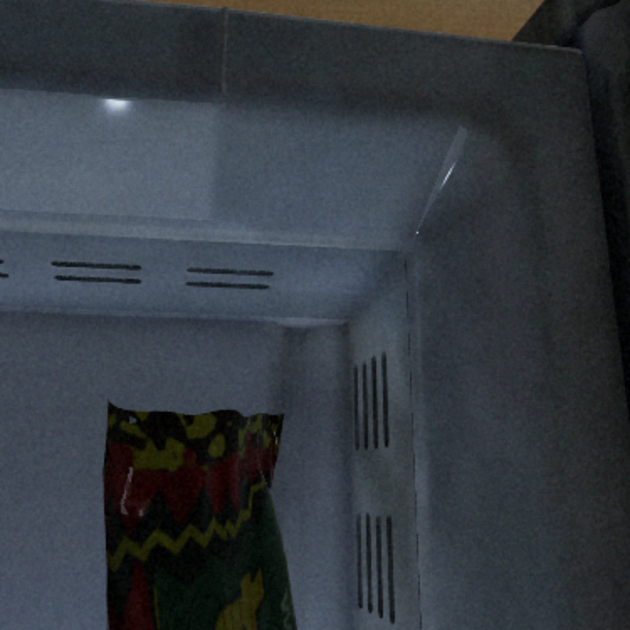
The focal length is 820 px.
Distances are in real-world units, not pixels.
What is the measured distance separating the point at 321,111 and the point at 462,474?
0.10 metres

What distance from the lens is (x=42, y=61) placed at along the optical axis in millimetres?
202

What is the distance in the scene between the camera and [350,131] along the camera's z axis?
0.733 ft

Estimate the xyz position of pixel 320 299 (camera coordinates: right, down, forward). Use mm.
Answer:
(2, -6, 309)

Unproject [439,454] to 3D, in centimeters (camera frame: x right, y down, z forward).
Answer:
(3.4, 3.7, 23.7)

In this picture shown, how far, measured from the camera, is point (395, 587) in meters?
0.27

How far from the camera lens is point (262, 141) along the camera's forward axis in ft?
0.73

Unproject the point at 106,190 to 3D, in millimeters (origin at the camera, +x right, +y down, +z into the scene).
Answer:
(-59, -35, 228)

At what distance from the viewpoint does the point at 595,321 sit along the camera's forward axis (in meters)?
0.22

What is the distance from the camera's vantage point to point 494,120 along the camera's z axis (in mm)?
224

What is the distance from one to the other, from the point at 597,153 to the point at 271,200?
0.09 meters

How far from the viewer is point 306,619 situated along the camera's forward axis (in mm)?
316

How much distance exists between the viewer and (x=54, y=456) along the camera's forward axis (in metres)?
0.30

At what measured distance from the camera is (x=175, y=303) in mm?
307

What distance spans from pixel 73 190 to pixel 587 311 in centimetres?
14.2

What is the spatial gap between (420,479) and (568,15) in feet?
0.50
